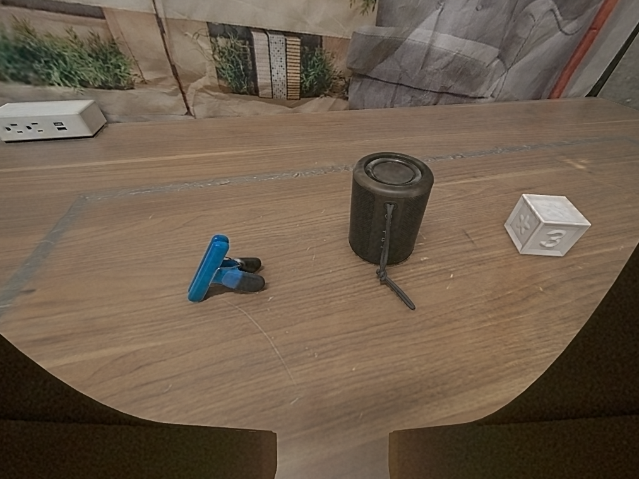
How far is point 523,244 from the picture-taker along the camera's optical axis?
291mm

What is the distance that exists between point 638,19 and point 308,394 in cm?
112.6

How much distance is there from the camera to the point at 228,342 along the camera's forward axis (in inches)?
9.71

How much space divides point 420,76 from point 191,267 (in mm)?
656

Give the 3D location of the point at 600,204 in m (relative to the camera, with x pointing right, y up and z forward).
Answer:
(0.431, 0.054, 0.352)

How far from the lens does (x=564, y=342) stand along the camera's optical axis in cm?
22.3

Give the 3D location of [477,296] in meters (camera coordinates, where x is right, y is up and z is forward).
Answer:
(0.167, -0.058, 0.261)

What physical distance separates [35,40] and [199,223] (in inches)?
18.52

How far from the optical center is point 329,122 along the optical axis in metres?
0.59

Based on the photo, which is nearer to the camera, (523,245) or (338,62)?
(523,245)

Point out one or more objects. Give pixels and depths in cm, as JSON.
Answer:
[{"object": "blue bag clip", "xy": [244, 268], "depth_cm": 28.2}, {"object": "black speaker", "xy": [386, 240], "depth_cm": 24.9}, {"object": "white power adapter box", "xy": [78, 113], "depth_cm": 51.1}]

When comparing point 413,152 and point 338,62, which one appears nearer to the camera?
point 413,152

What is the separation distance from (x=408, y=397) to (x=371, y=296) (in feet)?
0.30

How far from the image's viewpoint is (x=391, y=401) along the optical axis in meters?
0.20

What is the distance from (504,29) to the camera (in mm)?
546

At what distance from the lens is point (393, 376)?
217mm

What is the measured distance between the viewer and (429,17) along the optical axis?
0.54m
